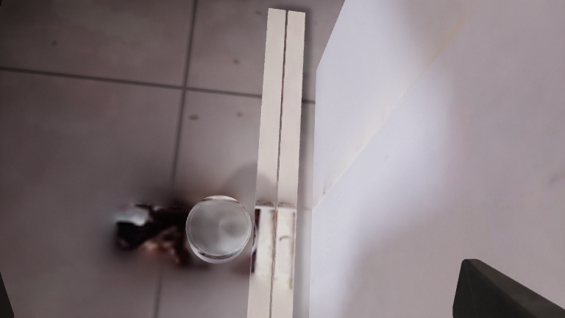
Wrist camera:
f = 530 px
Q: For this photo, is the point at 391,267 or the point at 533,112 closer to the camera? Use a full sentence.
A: Of the two, the point at 391,267 and the point at 533,112, the one nearest the camera is the point at 533,112.
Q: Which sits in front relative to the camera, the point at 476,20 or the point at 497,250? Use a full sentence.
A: Measured from the camera, the closer of the point at 476,20 and the point at 497,250 is the point at 497,250.
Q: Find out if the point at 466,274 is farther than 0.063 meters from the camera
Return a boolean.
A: True
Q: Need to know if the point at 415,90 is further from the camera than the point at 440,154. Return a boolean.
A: True
